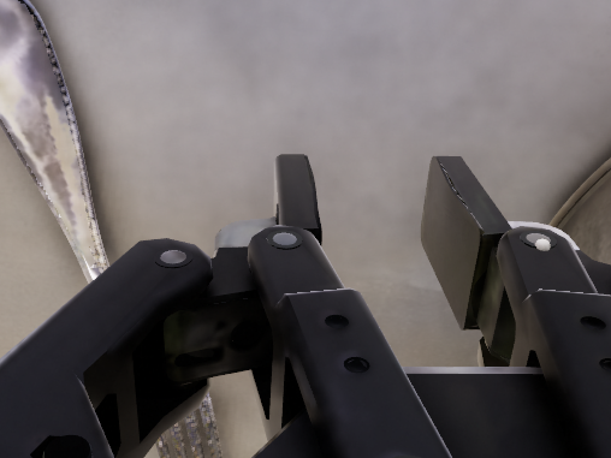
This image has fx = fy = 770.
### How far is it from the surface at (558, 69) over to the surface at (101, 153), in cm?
13.3 cm

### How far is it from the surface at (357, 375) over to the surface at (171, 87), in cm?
14.5 cm

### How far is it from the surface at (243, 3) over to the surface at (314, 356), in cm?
13.5 cm

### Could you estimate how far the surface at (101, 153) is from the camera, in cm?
22.7 cm

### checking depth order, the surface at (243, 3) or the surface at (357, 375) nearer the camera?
The surface at (357, 375)

